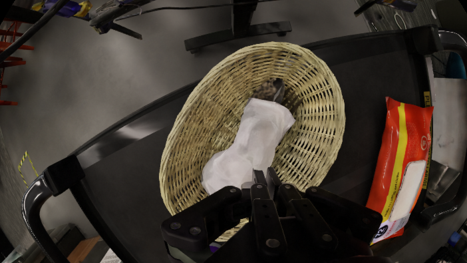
I need to point straight at the wicker basket located at (x=249, y=51). How much left/right, how much up/down in cm? Use signs: + is right and down.

-1.1, -11.4

fingertips to the wicker basket located at (x=249, y=51), forward component along the gripper's pointing direction only in cm?

1.6

